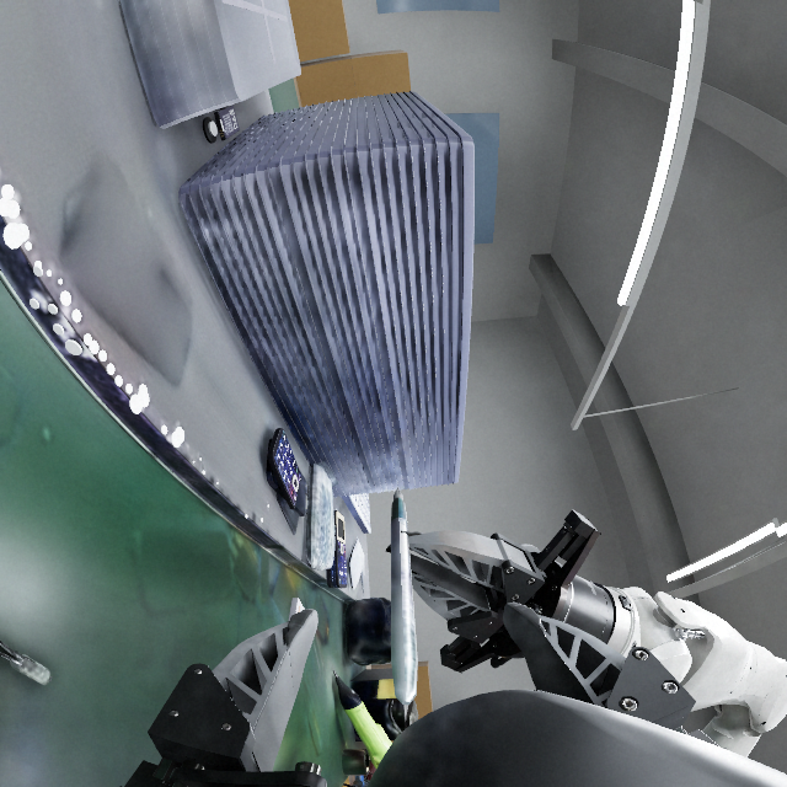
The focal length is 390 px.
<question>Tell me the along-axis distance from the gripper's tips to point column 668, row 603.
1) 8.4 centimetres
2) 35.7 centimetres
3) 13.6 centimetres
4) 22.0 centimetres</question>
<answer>1)</answer>
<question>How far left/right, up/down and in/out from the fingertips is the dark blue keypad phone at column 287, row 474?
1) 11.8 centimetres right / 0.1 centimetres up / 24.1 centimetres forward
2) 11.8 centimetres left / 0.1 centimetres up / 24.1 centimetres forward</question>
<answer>2)</answer>
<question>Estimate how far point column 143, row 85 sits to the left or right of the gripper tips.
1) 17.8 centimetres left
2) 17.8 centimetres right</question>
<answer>1)</answer>
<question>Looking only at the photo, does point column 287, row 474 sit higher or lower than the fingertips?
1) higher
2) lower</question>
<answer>1)</answer>
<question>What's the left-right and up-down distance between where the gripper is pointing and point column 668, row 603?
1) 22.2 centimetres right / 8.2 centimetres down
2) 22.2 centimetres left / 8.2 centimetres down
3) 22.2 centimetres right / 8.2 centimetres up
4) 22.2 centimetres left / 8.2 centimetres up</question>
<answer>1)</answer>
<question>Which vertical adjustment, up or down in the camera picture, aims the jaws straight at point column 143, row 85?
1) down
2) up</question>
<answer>2)</answer>
